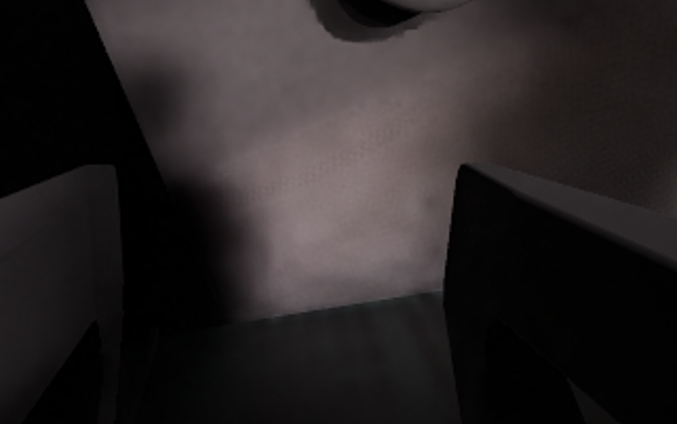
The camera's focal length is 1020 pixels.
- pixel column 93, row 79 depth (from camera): 24 in
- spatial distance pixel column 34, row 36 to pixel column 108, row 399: 22 in
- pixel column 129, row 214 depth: 25 in
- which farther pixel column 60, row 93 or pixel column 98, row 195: pixel column 60, row 93
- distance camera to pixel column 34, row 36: 24 in
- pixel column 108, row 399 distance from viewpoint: 3 in
